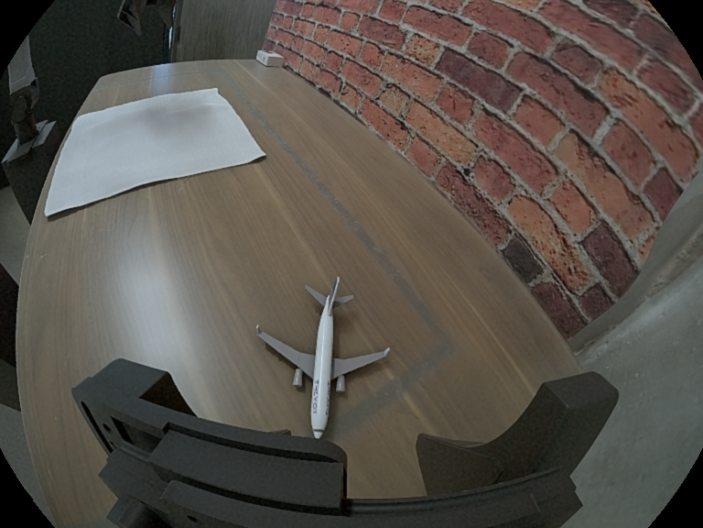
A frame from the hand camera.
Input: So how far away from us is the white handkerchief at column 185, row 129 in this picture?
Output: Close to 42.3 cm.
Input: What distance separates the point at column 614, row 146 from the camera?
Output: Around 24.0 cm.
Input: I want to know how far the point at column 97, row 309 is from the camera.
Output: The point at column 97, row 309 sits about 19.5 cm away.
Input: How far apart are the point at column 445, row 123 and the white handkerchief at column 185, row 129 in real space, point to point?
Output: roughly 51.9 cm
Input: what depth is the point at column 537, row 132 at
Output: It's 34.3 cm away.
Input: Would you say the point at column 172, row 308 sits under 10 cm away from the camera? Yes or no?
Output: no
